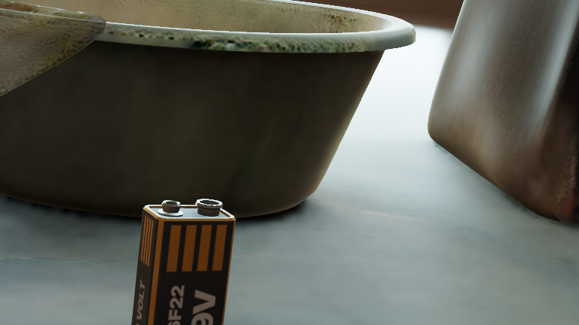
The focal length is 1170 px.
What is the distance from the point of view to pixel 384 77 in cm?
123.2

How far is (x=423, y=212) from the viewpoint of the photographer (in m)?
0.612

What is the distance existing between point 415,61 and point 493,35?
72.2cm

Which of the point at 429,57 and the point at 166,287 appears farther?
the point at 429,57

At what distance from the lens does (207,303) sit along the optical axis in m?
0.362

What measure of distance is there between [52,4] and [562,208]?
316mm

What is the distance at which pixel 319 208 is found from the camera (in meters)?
0.593

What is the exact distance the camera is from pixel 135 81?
1.590 ft

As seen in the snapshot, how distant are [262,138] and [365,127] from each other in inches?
14.34

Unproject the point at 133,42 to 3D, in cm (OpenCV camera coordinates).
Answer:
(-6.2, -4.8, 46.4)

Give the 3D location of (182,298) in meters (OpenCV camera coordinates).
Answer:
(-0.033, 0.041, 0.357)

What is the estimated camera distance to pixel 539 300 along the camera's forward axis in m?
0.476

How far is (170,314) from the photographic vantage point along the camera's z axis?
0.357 m

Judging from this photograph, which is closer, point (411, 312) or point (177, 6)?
point (411, 312)

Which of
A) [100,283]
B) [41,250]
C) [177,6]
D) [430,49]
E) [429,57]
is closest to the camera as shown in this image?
[100,283]

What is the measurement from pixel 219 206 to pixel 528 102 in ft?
1.135

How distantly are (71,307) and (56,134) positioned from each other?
0.120 metres

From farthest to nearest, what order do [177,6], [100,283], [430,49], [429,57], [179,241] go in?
[430,49], [429,57], [177,6], [100,283], [179,241]

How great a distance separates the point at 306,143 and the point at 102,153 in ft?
0.319

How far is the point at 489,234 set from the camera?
0.582 metres

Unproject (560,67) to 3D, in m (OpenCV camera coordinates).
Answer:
(0.145, -0.051, 0.629)

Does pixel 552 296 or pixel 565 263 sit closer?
pixel 552 296

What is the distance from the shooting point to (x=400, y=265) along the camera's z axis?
0.504 m
